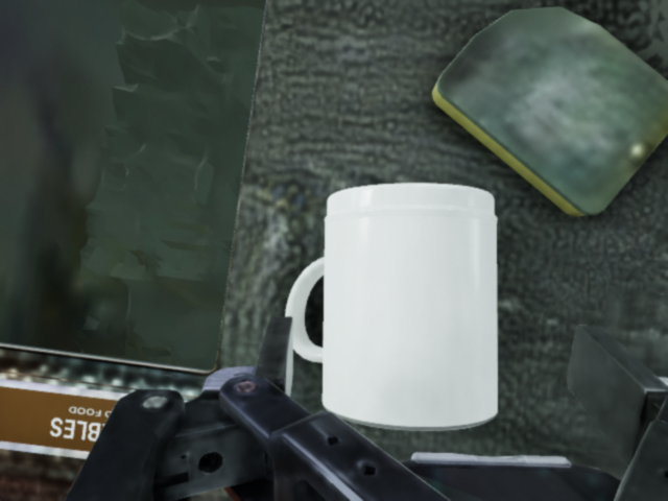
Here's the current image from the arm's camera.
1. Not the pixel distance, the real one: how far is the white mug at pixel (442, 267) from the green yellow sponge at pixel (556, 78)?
I get 11.6 centimetres.
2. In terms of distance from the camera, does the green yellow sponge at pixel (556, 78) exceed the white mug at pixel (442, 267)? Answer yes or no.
Yes
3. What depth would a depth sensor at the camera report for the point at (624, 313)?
24.1 centimetres from the camera.
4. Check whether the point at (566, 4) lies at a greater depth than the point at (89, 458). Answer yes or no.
Yes
